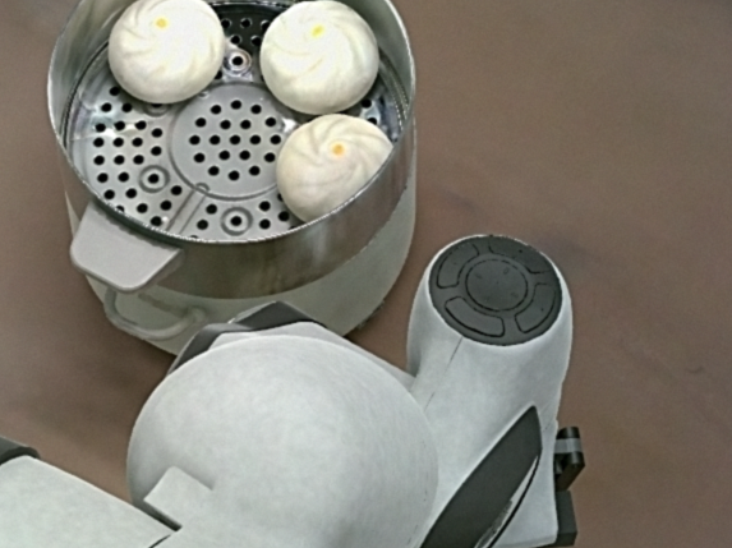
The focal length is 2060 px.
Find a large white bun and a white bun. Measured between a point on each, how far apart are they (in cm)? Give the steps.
Large white bun: at (184, 38), depth ≈ 138.8 cm
White bun: at (337, 65), depth ≈ 136.8 cm
Gap in the image plane ≈ 10.3 cm
Depth gap = 138.8 − 136.8 = 2.0 cm
Total distance = √(gap in the image plane² + depth gap²) = √(10.3² + 2.0²) = 10.5 cm
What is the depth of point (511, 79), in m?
1.56
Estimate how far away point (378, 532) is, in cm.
78.1
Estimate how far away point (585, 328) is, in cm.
145.8
